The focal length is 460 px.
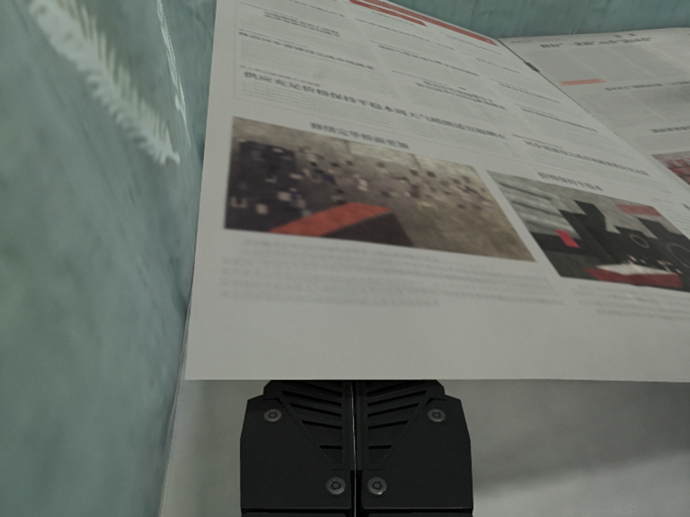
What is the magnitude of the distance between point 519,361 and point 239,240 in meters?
0.10

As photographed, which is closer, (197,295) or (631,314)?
(197,295)

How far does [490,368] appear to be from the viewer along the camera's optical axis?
0.463 feet

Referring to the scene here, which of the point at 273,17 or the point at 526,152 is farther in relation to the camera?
the point at 273,17

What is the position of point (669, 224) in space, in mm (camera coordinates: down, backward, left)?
(-21, -285, -201)

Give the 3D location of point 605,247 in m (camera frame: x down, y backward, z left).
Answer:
(-0.006, -0.229, -0.129)

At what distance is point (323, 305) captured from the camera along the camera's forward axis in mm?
141

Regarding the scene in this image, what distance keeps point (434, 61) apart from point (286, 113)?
227 mm

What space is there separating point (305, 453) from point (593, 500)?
0.15m

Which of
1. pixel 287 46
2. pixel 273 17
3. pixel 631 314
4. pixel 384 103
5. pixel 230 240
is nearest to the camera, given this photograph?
pixel 230 240

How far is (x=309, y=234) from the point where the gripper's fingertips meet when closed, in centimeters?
4.6

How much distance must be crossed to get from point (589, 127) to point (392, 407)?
38.3 centimetres

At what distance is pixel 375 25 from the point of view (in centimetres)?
44.0

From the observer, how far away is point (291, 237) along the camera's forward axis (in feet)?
0.53

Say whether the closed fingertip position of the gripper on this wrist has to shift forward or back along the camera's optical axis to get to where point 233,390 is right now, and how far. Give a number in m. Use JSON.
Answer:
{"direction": "forward", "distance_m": 0.063}

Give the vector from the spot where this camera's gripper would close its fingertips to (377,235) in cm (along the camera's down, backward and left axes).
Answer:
(-4.3, -0.4, -1.0)

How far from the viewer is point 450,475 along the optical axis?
4.21 inches

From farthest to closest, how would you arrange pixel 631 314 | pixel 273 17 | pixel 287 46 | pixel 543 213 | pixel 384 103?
1. pixel 273 17
2. pixel 287 46
3. pixel 384 103
4. pixel 543 213
5. pixel 631 314

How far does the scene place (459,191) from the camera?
0.23 metres

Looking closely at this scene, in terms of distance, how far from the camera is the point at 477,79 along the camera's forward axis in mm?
407

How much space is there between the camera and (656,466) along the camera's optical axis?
0.21m

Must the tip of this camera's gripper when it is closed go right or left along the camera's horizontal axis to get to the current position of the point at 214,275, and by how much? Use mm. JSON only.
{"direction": "left", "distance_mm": 42}

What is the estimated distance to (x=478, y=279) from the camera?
0.17 m

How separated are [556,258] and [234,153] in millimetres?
146

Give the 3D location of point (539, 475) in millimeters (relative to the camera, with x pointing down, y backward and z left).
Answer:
(96, -203, -86)

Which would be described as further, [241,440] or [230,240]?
[230,240]
